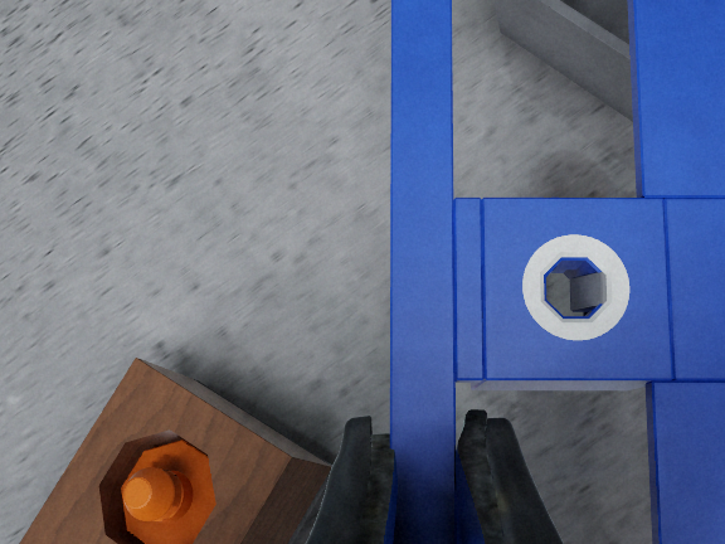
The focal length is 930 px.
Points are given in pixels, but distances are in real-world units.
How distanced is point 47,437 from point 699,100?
0.210 meters

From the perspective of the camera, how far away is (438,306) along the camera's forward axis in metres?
0.130

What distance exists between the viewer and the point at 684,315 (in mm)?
128

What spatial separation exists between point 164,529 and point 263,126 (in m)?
0.121

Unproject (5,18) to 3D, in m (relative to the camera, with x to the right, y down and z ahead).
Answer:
(-0.120, -0.085, 0.319)

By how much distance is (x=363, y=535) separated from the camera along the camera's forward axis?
0.109m

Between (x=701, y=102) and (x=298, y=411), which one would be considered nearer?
(x=701, y=102)

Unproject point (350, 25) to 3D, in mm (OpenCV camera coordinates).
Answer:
(-4, -75, 285)

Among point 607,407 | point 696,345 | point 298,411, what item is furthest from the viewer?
point 298,411

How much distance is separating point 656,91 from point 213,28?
0.193m

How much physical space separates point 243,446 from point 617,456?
0.304ft

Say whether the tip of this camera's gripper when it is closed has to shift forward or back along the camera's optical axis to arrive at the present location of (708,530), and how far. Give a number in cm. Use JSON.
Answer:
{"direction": "back", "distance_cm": 1.8}

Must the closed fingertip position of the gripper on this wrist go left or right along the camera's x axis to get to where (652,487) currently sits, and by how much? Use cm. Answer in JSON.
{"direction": "right", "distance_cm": 3.1}

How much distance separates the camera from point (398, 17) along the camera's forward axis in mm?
138

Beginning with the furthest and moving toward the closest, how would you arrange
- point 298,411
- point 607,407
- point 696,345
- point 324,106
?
point 324,106
point 298,411
point 607,407
point 696,345

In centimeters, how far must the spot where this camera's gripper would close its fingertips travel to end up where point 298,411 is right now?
11.9

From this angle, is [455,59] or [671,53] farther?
[455,59]

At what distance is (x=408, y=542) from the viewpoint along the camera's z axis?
124mm

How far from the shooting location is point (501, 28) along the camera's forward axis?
0.876 ft

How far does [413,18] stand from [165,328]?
0.159 metres

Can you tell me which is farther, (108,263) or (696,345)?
(108,263)

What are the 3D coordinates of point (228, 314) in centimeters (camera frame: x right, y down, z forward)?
(-3.8, 1.2, 26.9)

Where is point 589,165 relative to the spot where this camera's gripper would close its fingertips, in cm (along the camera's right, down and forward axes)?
(5.4, -5.6, 11.3)

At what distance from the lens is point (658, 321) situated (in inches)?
5.04

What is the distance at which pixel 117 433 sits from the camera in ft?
0.743

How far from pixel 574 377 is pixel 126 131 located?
20.5 centimetres

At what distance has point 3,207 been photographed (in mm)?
298
